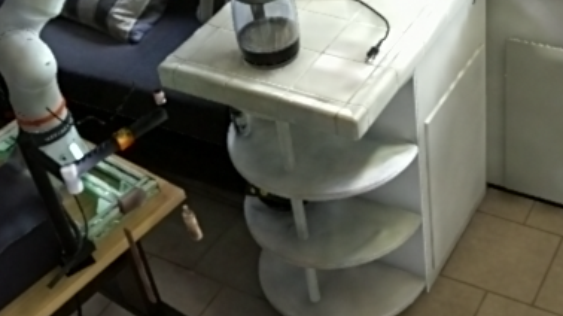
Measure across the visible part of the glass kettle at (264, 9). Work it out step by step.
True size: about 15.1 cm
Endpoints: (232, 13), (296, 6)
Size in the image = sqrt((296 - 232)^2 + (13 - 6)^2) = 64 px
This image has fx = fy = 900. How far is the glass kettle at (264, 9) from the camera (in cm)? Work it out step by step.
Distance = focal length * true size / size in the image = 900 * 15.1 / 64 = 212.3 cm
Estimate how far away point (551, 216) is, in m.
2.999
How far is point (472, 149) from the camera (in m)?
2.822
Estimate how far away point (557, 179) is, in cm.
292.0
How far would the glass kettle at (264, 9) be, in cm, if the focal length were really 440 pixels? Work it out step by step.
Distance = focal length * true size / size in the image = 440 * 15.1 / 64 = 103.8 cm
